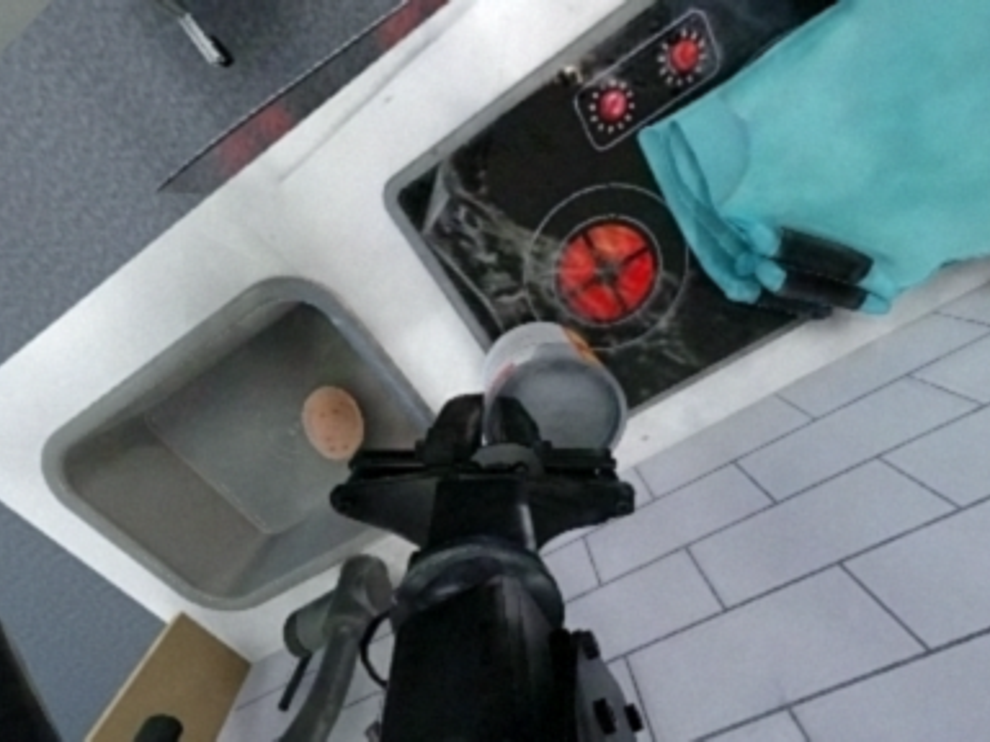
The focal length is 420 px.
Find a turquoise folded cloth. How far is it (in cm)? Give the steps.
Position in the image: (754, 184)
Opposite edges: (799, 28), (933, 274)
Size in the image = sqrt((933 - 799)^2 + (274 - 28)^2) = 280 px
Actual size: about 14.3 cm
Depth = focal length * actual size / size in the image = 420 * 14.3 / 280 = 21.4 cm
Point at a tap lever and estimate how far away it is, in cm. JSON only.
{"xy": [300, 653], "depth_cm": 28.3}
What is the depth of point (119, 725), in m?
0.259
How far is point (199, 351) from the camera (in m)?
0.242
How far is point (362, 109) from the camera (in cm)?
20.4
